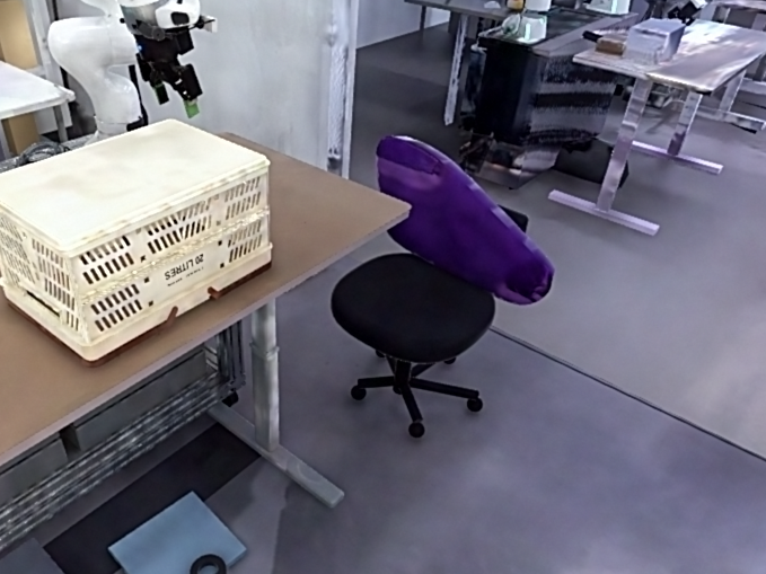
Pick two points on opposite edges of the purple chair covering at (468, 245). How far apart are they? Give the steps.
Real size ≈ 61.5 cm
Edge pixels: (375, 152), (527, 304)
Size in pixels = √((527 − 375)² + (304 − 152)²) = 215 px
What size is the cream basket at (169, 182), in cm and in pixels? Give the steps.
Real size ≈ 44.7 cm
Edge pixels: (2, 285), (268, 199)
Size in pixels = √((268 − 2)² + (285 − 199)²) = 280 px
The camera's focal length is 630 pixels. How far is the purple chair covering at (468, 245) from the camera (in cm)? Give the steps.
Distance = focal length × real size ÷ size in pixels = 630 × 61.5 ÷ 215 = 180.2 cm
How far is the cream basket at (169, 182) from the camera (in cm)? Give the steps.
Distance = focal length × real size ÷ size in pixels = 630 × 44.7 ÷ 280 = 100.6 cm
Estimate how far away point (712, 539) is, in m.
1.720
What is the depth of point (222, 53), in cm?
267.2
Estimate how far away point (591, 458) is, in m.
1.936
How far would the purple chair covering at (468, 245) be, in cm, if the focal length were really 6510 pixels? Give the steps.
Distance = focal length × real size ÷ size in pixels = 6510 × 61.5 ÷ 215 = 1862.2 cm
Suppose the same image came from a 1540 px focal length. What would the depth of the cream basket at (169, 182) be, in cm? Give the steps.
Distance = focal length × real size ÷ size in pixels = 1540 × 44.7 ÷ 280 = 245.8 cm
